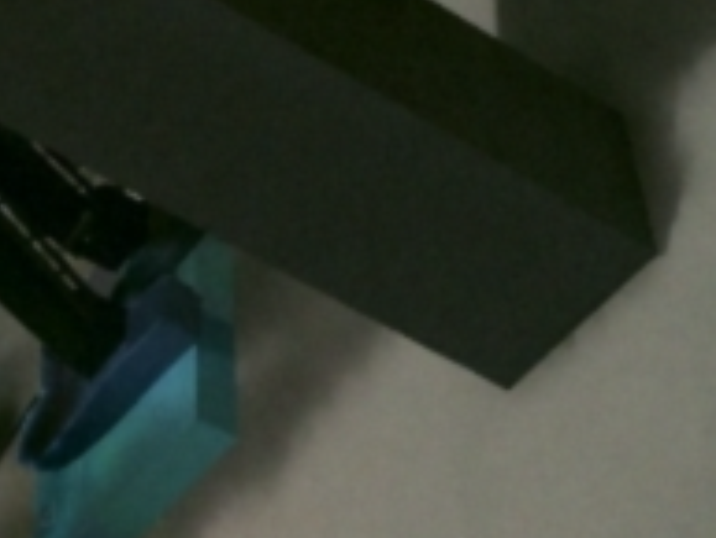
- Find the distance between the teal box near <68, 502> and the camera.
- ~178cm
- Depth-wise, point <309, 146> or point <317, 513>: which comes first?
- Point <309, 146>
- How far is it from point <98, 246> over to the teal box near <68, 502>?
- ~22cm
- distance point <317, 513> and point <183, 309>
- ~27cm
- Figure out whether point <487, 506> or point <98, 246> is nearer the camera.
- Point <487, 506>
- depth from camera for point <64, 31>
- ~116cm
- Work out how far point <120, 64> is from the camera's viewpoint.
- ~118cm
- Let me check the distance from point <309, 146> to point <120, 64>.
- ~12cm
